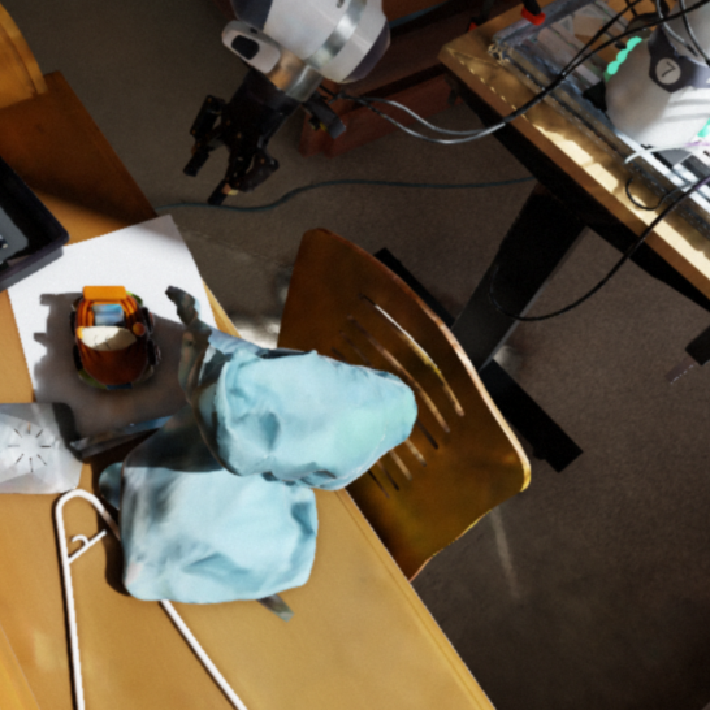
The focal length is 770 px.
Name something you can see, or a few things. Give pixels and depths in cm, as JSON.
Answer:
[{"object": "orange toy car", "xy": [116, 342], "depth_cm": 81.2}, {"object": "light blue cloth", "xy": [221, 532], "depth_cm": 75.7}]

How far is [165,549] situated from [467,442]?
0.372 metres

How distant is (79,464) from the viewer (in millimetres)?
799

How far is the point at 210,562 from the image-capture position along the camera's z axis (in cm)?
75.9

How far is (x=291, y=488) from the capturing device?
2.737 ft

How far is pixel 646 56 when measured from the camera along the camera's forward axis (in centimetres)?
106.6

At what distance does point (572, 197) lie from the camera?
118.8 centimetres

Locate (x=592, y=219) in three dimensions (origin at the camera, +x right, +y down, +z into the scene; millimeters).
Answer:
(358, -207, 1186)

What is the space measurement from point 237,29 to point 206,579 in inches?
24.20

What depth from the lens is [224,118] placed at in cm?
97.4

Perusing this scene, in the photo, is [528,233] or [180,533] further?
[528,233]

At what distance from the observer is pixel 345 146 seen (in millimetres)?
2024

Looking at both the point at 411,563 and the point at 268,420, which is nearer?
the point at 268,420

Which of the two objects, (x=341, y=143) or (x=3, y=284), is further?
(x=341, y=143)

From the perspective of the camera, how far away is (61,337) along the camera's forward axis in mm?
860

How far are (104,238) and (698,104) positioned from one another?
2.662 ft

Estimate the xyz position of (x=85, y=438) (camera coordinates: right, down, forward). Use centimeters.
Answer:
(-28.5, 8.9, 80.2)

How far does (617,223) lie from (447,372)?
421mm
